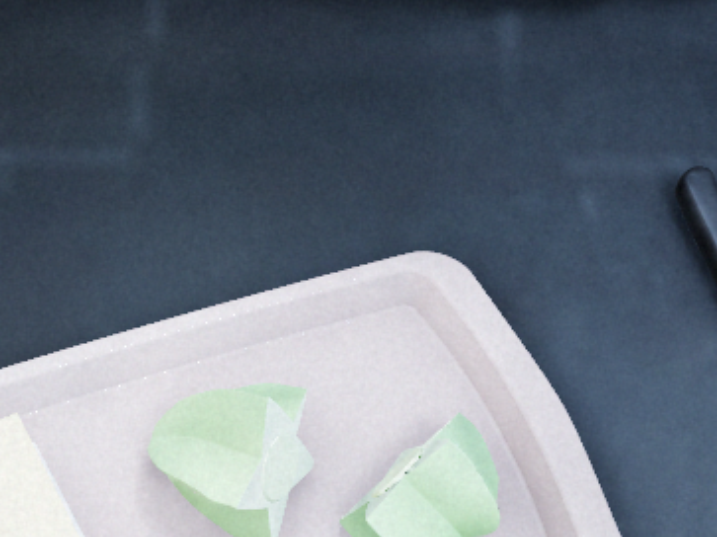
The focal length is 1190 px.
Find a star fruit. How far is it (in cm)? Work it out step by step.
Position in the image: (257, 427)
Edges: (166, 413), (301, 477)
Span in pixels = √((301 − 166)² + (477 − 413)²) = 149 px
Physical span ≈ 4.4 cm
Distance = focal length × physical span ÷ span in pixels = 1190 × 4.4 ÷ 149 = 35.1 cm
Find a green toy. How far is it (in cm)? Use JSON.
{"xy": [433, 498], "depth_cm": 33.4}
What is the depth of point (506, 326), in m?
0.390
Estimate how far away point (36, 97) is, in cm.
44.8
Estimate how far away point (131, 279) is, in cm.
40.6
